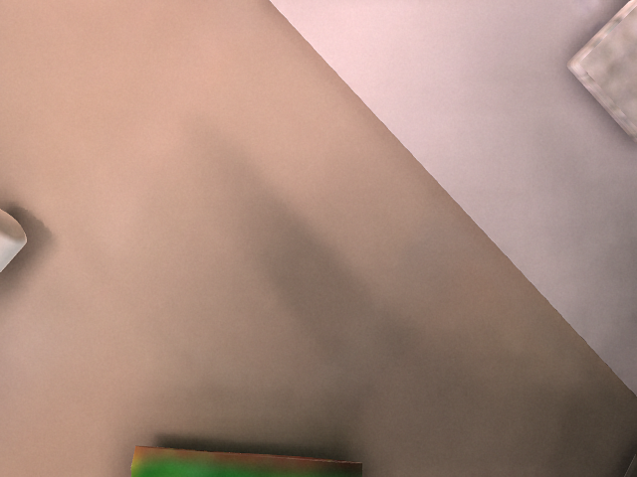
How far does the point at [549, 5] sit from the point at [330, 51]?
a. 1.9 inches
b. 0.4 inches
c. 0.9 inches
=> a
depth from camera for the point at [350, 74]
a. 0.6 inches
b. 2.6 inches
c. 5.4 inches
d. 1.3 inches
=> c
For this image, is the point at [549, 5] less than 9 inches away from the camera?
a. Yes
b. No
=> a
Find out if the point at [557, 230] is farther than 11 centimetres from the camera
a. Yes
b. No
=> a
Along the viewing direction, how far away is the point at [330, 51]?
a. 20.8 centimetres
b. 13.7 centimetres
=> b
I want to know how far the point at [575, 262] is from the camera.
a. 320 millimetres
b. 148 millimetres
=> b
